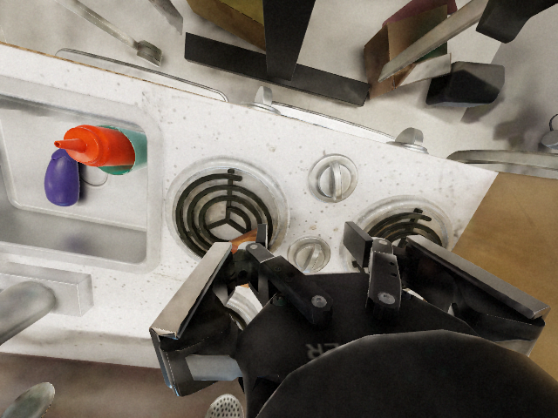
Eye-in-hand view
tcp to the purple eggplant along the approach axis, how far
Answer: 4 in
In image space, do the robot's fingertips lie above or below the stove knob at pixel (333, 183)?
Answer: below
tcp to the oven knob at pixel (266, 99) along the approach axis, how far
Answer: 3 in
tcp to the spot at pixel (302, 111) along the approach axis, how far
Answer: 7 in
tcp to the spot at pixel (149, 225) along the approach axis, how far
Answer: 2 in
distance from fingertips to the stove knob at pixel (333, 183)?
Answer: 2 in
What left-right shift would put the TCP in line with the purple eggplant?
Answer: left 11 in
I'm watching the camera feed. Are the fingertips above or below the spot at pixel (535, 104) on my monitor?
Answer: below
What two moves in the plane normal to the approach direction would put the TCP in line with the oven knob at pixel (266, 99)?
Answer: left 1 in; up 5 in
